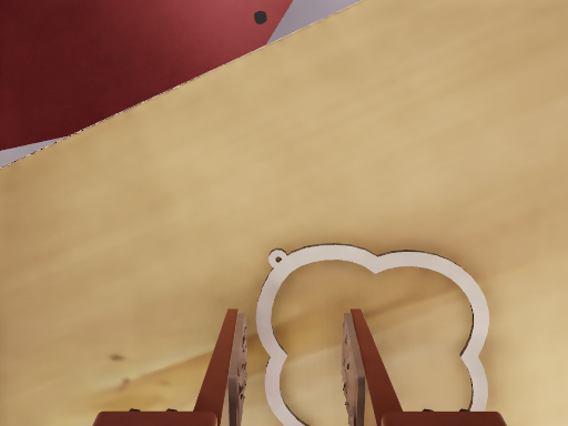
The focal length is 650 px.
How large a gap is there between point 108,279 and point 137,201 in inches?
1.17

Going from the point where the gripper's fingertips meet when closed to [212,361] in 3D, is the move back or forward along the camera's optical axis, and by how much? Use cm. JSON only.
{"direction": "back", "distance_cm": 3.4}

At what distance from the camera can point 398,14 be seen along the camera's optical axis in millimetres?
196

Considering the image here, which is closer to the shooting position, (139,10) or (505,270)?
(505,270)

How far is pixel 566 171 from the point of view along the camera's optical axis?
21.0 cm

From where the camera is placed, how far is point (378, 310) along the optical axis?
0.735 feet

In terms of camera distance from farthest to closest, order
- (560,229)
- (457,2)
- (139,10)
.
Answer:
(139,10) → (560,229) → (457,2)

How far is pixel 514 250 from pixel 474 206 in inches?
0.83

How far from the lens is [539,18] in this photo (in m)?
0.20

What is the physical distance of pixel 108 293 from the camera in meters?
0.22

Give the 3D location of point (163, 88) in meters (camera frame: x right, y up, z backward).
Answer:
(-0.126, 0.130, -0.675)

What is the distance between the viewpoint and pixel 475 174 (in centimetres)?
21.0

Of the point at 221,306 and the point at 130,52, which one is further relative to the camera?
the point at 130,52

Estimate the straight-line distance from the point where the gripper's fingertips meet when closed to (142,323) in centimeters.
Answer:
5.6

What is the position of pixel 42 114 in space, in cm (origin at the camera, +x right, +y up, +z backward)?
(-25.5, 10.4, -68.3)

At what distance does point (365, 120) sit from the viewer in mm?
205

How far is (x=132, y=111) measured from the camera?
0.20m

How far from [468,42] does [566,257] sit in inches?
3.16

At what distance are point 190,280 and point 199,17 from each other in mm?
491

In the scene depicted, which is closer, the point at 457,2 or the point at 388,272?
the point at 457,2

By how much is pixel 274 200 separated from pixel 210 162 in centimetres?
2.4

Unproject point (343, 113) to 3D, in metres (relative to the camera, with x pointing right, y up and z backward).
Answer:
(0.019, 0.031, -0.205)

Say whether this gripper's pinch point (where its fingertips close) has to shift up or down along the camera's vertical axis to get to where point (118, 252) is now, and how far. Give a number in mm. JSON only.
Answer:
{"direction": "up", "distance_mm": 28}

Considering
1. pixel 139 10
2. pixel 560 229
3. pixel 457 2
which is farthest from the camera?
pixel 139 10

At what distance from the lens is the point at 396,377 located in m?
0.23

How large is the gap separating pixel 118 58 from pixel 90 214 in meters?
0.49

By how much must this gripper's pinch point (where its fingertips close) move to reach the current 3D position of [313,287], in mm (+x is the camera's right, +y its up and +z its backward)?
(7, 16, -15)
